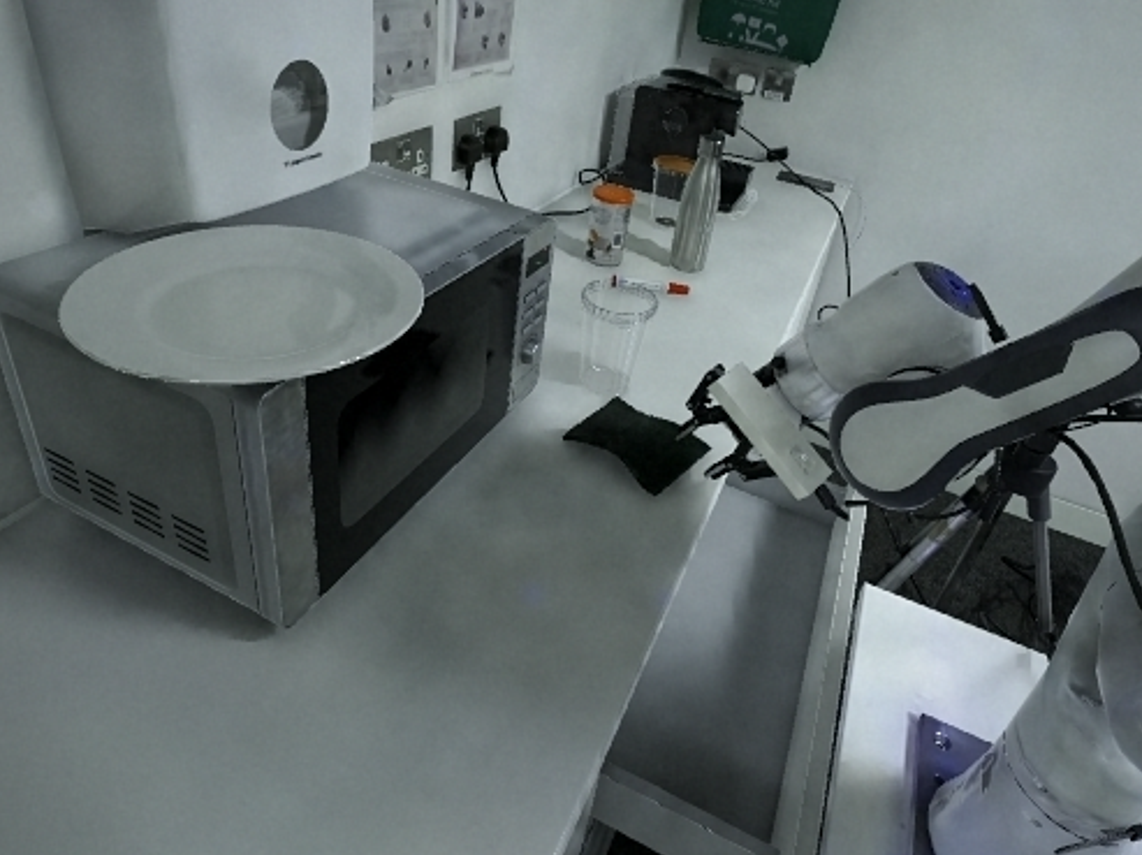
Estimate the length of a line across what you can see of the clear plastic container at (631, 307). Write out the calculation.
True span ~ 15.3 cm
Edges: (618, 280), (618, 393)
Span in pixels = 393 - 280 = 113 px
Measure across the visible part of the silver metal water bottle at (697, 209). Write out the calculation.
True span ~ 21.5 cm
Edges: (685, 273), (708, 157)
Span in pixels = sqrt((708 - 685)**2 + (273 - 157)**2) = 118 px
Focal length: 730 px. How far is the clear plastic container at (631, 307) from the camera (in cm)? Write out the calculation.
Depth = focal length * true span / span in pixels = 730 * 15.3 / 113 = 98.8 cm
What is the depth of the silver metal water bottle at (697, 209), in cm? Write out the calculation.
Depth = focal length * true span / span in pixels = 730 * 21.5 / 118 = 133.0 cm
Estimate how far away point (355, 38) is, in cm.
70.3
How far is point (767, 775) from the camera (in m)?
0.76
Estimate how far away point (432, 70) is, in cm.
105.0
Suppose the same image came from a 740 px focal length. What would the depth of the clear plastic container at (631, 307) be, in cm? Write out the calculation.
Depth = focal length * true span / span in pixels = 740 * 15.3 / 113 = 100.2 cm
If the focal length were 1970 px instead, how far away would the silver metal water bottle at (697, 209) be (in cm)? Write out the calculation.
Depth = focal length * true span / span in pixels = 1970 * 21.5 / 118 = 358.9 cm
